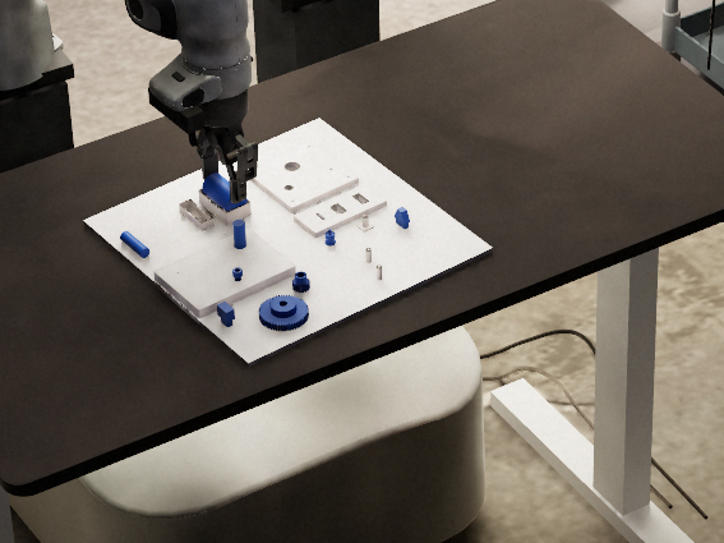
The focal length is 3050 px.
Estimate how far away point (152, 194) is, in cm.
405.1
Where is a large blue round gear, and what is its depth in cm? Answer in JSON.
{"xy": [284, 305], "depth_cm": 382.4}
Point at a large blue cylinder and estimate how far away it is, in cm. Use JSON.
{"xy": [217, 189], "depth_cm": 399.0}
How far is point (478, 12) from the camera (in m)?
4.400
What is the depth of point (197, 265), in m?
3.898
